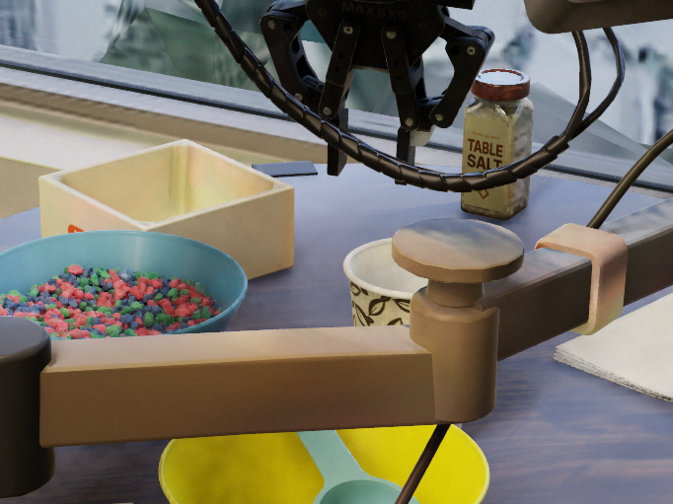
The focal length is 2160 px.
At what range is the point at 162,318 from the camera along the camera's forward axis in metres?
1.390

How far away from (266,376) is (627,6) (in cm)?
21.2

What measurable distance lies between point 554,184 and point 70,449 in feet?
1.865

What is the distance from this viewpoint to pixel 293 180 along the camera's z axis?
172.6 centimetres

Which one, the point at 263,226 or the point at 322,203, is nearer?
the point at 263,226

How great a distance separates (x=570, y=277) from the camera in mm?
746

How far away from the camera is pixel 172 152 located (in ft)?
5.294

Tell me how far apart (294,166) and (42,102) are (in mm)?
779

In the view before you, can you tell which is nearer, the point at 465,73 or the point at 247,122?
the point at 465,73

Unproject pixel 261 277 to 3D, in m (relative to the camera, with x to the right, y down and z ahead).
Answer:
(-0.053, 0.018, 1.545)

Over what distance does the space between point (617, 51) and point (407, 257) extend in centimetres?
50.4

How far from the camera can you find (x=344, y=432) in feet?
4.016

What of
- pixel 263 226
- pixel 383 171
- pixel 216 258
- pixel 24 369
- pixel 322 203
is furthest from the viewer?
pixel 322 203

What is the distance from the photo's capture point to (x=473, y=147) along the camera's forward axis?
1.641m

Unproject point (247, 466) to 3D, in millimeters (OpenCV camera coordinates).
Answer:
(-50, 120, 1211)

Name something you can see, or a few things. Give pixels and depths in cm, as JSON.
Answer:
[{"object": "blue bowl", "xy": [123, 248], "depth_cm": 144.0}]

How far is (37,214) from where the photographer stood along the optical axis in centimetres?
164.8

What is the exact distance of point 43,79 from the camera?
2.490 meters
